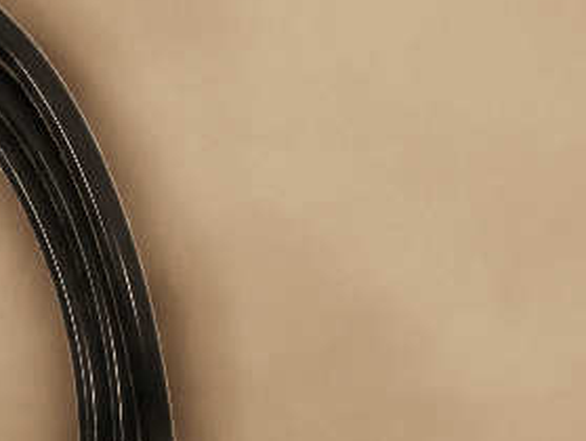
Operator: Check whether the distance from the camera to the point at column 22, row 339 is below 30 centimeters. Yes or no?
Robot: Yes
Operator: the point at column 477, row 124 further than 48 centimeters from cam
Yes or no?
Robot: No
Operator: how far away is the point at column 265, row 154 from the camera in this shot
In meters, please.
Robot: The depth is 0.200 meters.
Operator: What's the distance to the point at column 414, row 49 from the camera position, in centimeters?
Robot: Looks like 20.4 centimeters.
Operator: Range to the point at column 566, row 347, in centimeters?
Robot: About 21.0 centimeters.
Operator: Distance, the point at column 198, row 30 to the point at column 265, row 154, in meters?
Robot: Around 0.027 meters, point to point.
